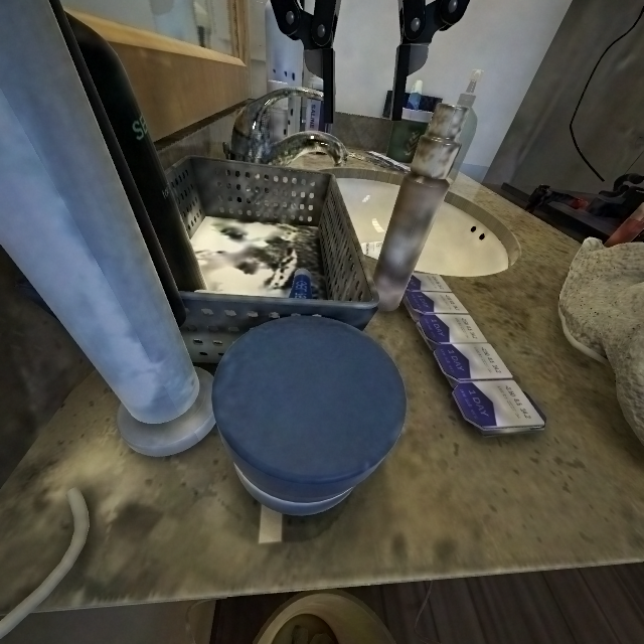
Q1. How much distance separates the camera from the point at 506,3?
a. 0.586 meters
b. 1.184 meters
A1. a

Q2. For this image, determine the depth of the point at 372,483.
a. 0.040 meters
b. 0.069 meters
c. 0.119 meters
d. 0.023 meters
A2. c

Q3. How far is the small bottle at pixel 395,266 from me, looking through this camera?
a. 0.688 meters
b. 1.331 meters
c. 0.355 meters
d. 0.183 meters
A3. d

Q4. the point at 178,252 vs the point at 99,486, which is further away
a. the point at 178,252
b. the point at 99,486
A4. a

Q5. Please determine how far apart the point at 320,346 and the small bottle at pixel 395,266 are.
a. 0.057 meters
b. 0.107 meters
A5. b

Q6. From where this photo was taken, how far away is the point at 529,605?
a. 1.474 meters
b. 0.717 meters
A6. b

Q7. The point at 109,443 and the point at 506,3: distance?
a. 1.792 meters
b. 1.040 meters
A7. b

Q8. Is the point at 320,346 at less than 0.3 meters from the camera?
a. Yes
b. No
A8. a

